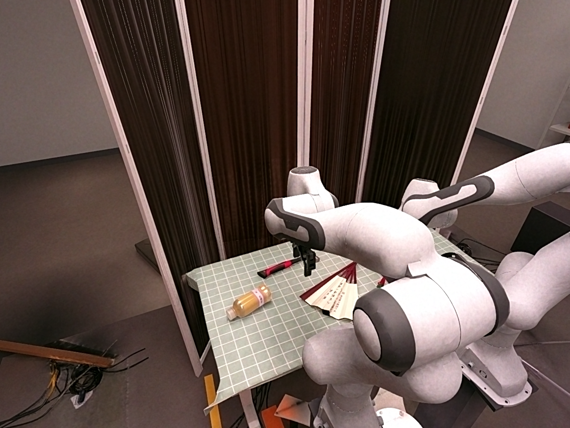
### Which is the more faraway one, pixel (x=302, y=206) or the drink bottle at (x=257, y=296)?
drink bottle at (x=257, y=296)

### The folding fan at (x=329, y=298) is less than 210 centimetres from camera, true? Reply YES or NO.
YES.

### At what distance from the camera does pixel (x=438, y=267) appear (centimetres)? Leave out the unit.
44.5

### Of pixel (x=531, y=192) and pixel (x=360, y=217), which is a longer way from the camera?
pixel (x=531, y=192)

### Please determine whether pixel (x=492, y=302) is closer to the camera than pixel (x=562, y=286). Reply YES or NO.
YES.

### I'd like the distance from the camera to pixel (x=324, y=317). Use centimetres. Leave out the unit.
120.1

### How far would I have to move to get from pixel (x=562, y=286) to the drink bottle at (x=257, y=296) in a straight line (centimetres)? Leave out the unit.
90.0

